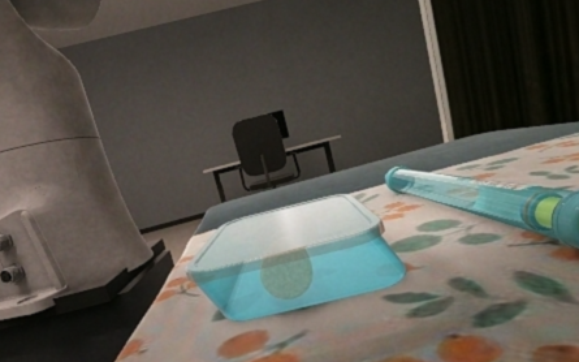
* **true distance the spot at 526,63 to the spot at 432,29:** 280 millimetres.
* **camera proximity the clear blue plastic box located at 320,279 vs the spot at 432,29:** The clear blue plastic box located at 320,279.
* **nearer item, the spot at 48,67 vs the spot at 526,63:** The spot at 48,67.
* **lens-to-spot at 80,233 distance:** 332 millimetres.
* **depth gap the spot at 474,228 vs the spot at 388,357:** 120 millimetres.
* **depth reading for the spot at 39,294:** 310 millimetres.
